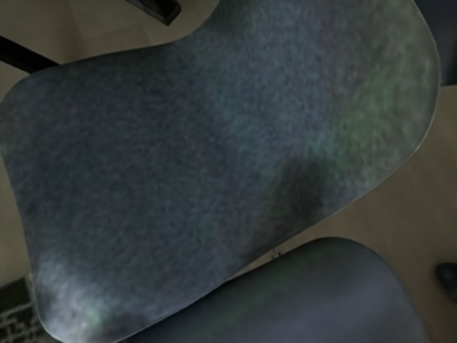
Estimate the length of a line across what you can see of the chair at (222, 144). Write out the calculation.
Real size ≈ 42.3 cm
Edges: (181, 38), (265, 253)
Apparent size = √((265 − 181)² + (253 − 38)²) = 231 px
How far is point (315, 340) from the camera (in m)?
0.646
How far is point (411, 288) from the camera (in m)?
1.130
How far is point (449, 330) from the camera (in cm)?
110.3
